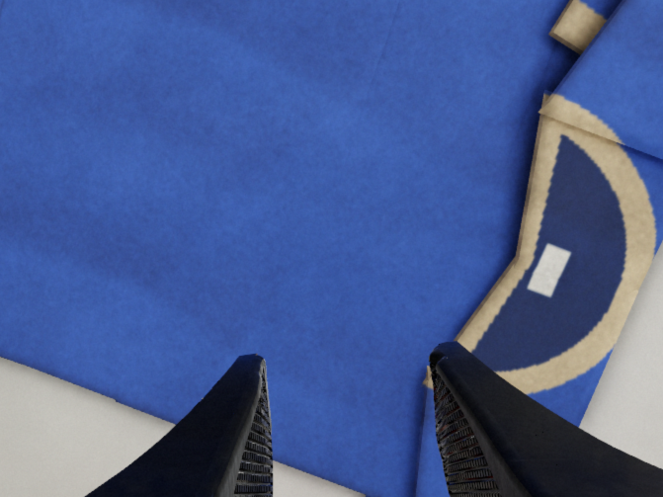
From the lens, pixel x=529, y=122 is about 254 millimetres away.
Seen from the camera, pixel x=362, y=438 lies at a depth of 275 millimetres.
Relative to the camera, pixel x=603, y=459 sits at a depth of 67 millimetres.
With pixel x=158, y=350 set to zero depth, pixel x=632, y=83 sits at -47 millimetres.
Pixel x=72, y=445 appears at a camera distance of 299 millimetres.
